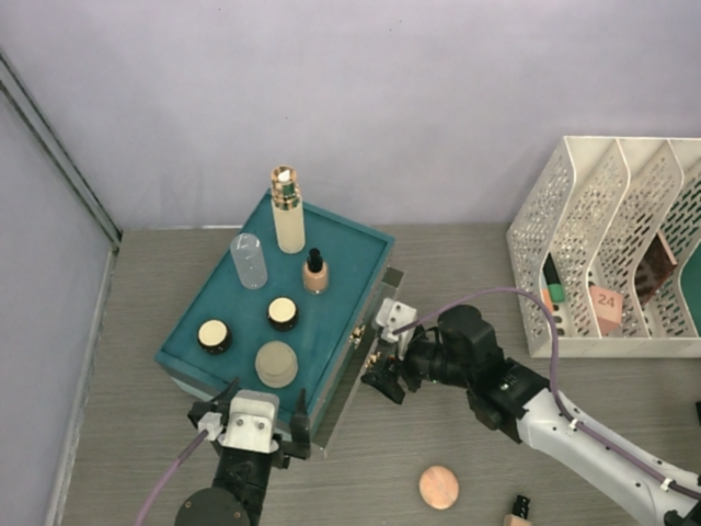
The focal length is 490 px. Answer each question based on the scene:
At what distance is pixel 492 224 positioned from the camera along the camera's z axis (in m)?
1.007

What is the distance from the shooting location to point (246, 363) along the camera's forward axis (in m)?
0.678

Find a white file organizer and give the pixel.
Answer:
[633, 162]

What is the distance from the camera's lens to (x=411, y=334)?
27.30 inches

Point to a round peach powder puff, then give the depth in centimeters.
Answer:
[440, 498], 74.3 centimeters

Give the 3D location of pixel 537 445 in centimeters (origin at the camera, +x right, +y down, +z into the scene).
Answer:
(21.7, 21.2, 57.2)

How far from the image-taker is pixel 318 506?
0.739 m

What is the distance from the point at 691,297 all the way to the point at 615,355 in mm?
171

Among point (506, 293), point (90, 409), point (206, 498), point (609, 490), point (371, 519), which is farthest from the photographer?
point (506, 293)

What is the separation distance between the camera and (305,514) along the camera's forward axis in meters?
0.734

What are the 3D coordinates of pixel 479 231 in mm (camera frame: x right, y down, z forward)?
(260, -63, 996)

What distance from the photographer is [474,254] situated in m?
0.969

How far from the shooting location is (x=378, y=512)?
739mm

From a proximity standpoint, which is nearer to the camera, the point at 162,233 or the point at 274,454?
the point at 274,454

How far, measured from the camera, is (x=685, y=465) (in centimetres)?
79.0

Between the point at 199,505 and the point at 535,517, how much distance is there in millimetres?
548

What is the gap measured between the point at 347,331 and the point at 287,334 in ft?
0.282

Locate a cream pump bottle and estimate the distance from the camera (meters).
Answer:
(290, 214), 0.675 meters

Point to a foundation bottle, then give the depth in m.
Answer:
(313, 285), 0.707 m

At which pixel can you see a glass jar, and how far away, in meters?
[284, 363], 0.637 meters

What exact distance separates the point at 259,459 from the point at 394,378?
25.7 centimetres

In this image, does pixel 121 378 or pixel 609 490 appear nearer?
pixel 609 490

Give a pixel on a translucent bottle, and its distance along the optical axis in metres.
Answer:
[248,260], 0.657 metres
